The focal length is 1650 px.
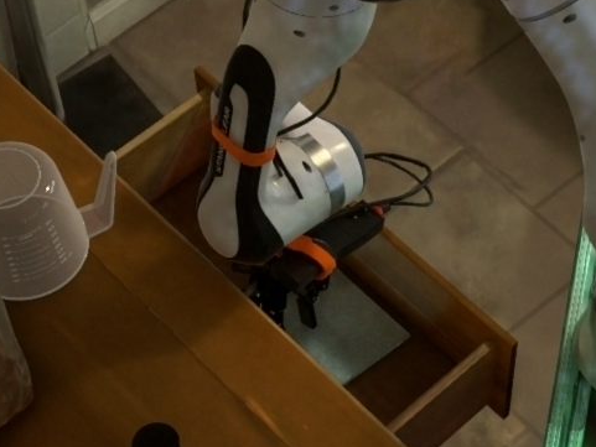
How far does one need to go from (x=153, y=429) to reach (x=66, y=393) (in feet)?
0.523

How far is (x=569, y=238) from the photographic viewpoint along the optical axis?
9.007 ft

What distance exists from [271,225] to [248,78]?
6.84 inches

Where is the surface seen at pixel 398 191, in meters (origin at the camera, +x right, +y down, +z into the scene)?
(0.171, -0.055, 2.816)

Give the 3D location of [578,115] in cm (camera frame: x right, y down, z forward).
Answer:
(23.3, -9.0, 136.7)

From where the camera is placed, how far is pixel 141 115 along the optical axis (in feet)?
9.593

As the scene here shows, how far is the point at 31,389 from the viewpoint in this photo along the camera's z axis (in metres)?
1.616

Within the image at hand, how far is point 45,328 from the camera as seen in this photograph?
1675 mm

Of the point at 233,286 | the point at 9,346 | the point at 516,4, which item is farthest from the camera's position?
the point at 233,286

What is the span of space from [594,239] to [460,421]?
53.4 centimetres

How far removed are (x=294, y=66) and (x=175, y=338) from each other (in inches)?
13.21

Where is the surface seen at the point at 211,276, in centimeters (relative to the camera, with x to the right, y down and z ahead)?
(-8.9, 5.5, 170.1)

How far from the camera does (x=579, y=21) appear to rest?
1.305 meters

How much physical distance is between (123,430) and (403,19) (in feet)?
5.182

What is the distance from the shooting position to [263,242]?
1599 millimetres

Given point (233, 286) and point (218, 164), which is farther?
point (233, 286)

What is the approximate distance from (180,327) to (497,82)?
55.20 inches

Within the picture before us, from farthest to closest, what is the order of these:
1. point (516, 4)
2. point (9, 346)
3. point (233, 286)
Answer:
point (233, 286), point (9, 346), point (516, 4)

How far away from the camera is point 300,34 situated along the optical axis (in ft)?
4.809

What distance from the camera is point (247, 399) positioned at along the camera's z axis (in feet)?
5.311

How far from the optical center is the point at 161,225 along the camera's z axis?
1.739 m

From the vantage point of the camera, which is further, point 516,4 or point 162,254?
point 162,254

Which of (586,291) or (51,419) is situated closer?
(51,419)
